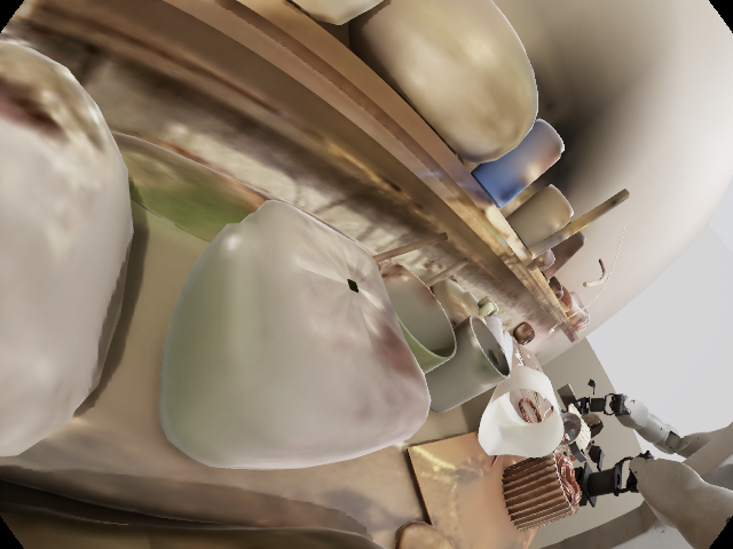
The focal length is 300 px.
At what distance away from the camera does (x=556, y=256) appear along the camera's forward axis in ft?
1.982

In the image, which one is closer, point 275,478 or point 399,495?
point 275,478

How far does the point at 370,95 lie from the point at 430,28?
0.083m

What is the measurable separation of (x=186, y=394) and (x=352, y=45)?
301 mm

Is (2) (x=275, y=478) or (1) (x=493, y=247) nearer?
(2) (x=275, y=478)

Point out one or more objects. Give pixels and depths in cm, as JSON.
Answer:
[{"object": "wound stator", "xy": [534, 479], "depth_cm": 32.9}, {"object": "white sheet roll", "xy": [503, 435], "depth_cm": 46.3}]

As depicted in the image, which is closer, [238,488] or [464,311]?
[238,488]

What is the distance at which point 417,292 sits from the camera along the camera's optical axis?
0.417 meters

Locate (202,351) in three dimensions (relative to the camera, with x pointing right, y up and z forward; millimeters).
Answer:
(-73, -34, 117)

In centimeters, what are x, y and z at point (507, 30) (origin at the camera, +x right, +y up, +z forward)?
(14.0, 24.1, 20.6)

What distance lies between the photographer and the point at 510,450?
394mm

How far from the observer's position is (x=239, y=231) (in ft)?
0.551

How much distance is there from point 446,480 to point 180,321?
0.329 m

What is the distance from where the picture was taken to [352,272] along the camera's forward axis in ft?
0.617

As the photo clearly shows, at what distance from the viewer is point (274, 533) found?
118 mm

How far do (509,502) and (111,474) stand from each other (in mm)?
490

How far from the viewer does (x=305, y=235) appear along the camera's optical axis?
0.177 metres

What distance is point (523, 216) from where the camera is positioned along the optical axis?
456mm
